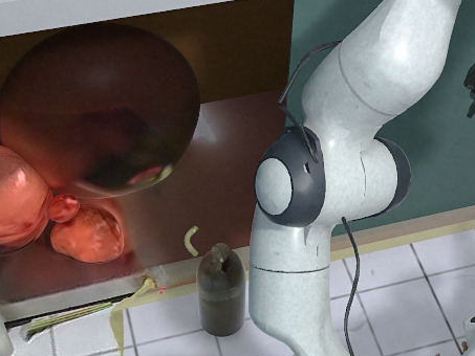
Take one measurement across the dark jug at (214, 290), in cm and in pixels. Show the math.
Actual size ~ 8.8 cm
Edge pixels: (197, 290), (246, 290)
Size in pixels = 246 - 197 = 49 px
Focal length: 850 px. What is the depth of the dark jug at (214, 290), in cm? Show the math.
Distance = focal length * actual size / size in pixels = 850 * 8.8 / 49 = 152.7 cm
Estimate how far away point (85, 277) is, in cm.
160.7
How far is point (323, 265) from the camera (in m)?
1.123
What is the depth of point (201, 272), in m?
1.497
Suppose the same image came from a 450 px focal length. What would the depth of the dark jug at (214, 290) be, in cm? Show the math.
Distance = focal length * actual size / size in pixels = 450 * 8.8 / 49 = 80.8 cm
